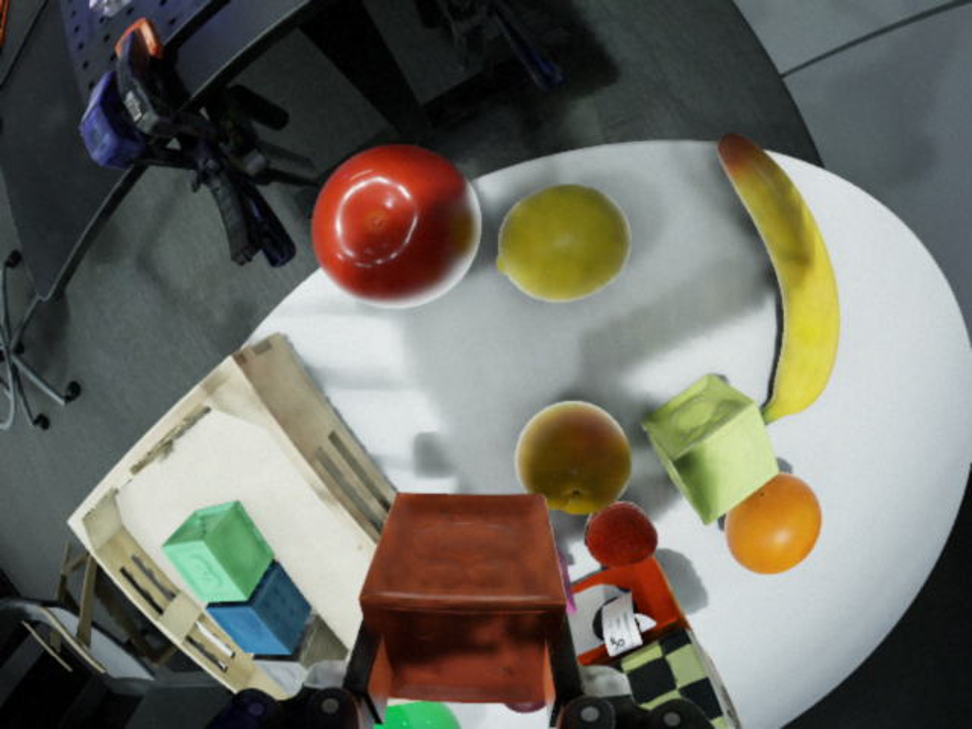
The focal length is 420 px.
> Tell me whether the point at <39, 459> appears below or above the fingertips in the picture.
above
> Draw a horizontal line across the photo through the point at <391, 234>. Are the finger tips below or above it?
below
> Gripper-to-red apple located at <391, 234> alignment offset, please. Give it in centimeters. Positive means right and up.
-2.9, 11.5
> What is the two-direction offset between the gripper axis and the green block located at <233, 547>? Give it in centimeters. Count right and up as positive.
-17.0, -7.8
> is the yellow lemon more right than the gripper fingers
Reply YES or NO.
YES
